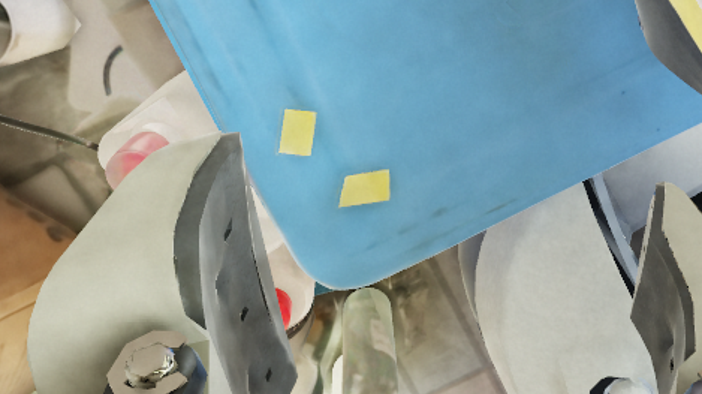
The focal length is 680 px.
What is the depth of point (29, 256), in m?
0.768
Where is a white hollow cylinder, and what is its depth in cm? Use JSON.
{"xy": [12, 38], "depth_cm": 67.8}
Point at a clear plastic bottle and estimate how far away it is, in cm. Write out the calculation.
Location: (359, 309)
Opposite edges: (343, 357), (396, 357)
Size in pixels = 396 - 343 = 53 px
True size ≈ 6.4 cm
Distance = focal length · true size / size in pixels = 680 · 6.4 / 53 = 82.1 cm
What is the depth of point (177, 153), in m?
0.093
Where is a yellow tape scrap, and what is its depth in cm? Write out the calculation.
Location: (373, 185)
Opposite edges: (342, 191), (389, 184)
Size in pixels = √((389 - 342)² + (191 - 184)²) = 48 px
True size ≈ 2.5 cm
Distance = focal length · true size / size in pixels = 680 · 2.5 / 48 = 35.4 cm
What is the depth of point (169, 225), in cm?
8.3
